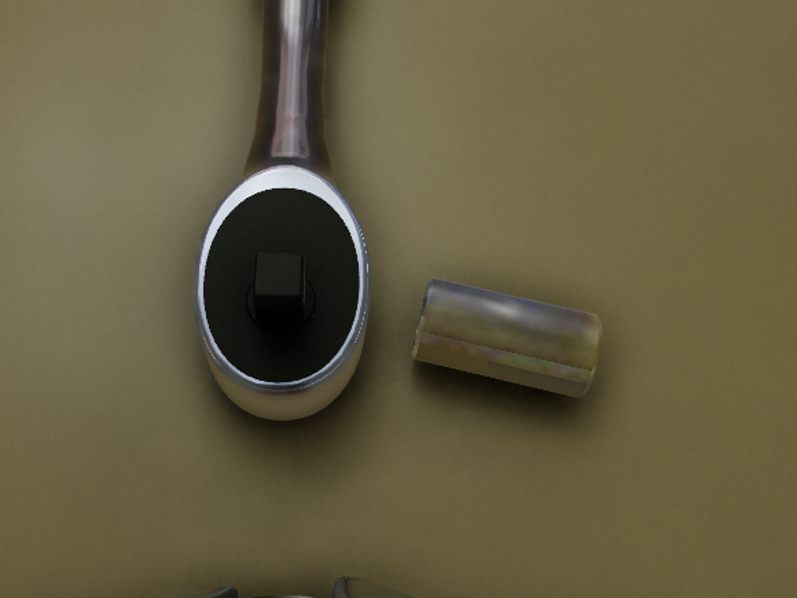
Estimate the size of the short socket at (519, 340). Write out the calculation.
Physical span ≈ 2.4 cm
Edge pixels: (419, 318), (599, 358)
Apparent span = sqrt((599 - 419)^2 + (358 - 318)^2) = 184 px
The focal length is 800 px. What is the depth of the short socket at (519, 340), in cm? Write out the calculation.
Distance = focal length * physical span / apparent span = 800 * 2.4 / 184 = 10.4 cm
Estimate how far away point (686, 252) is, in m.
0.126
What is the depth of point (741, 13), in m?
0.153
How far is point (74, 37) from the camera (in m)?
0.146
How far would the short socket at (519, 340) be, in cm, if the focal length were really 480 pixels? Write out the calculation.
Distance = focal length * physical span / apparent span = 480 * 2.4 / 184 = 6.3 cm
